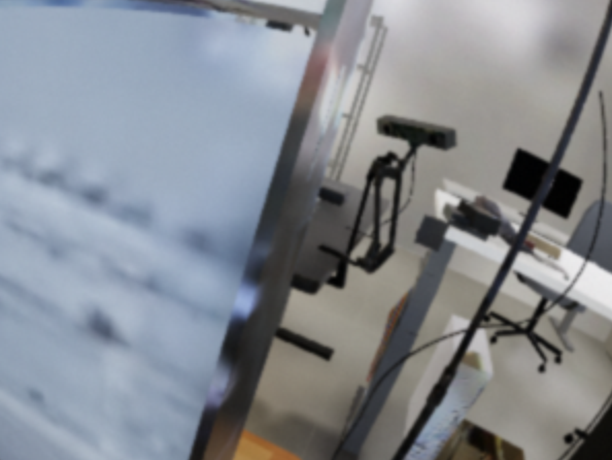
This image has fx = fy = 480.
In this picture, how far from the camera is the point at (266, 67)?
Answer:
242mm.
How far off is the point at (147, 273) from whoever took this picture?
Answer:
289mm.
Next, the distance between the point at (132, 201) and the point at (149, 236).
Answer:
24mm.
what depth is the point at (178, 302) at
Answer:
287mm.
